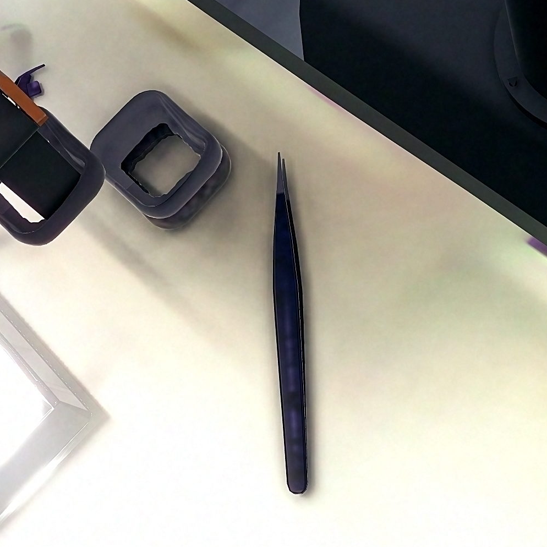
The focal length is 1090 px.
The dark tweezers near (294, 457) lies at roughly 41.4 centimeters from the camera.
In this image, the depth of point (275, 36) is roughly 148.5 centimeters.
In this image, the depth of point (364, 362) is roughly 42.6 centimeters.
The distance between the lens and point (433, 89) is 91.3 centimeters.
